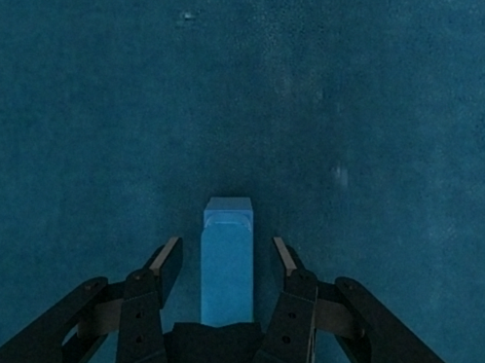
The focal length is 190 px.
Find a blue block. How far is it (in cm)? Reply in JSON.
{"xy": [226, 214], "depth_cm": 11.7}
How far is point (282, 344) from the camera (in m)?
0.055
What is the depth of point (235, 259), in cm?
10.4
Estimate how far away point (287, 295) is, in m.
0.073
